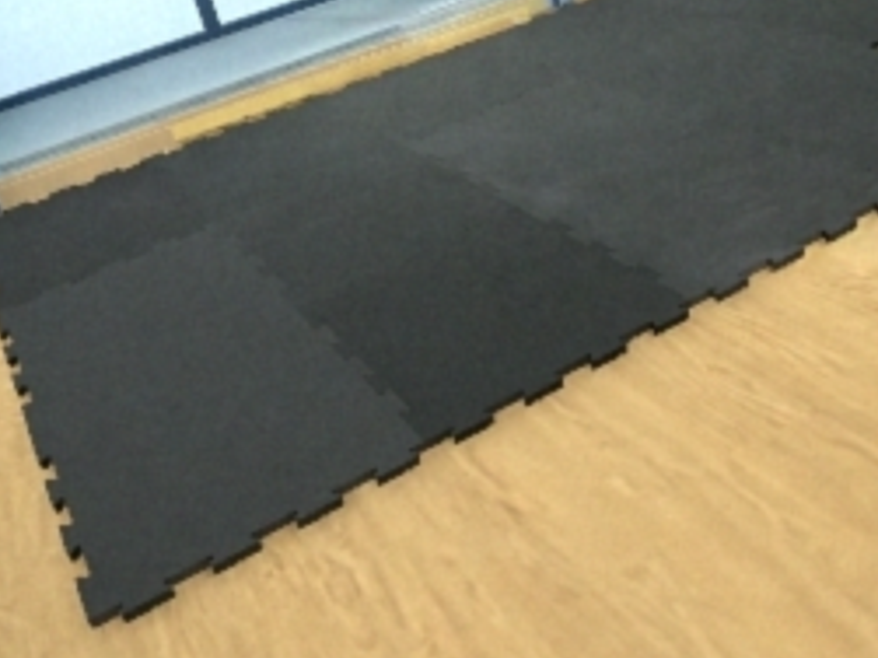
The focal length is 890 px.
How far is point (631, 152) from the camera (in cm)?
179.9
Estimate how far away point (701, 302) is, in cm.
137.4
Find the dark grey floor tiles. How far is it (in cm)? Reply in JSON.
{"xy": [323, 386], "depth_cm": 136.2}
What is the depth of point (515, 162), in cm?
186.5
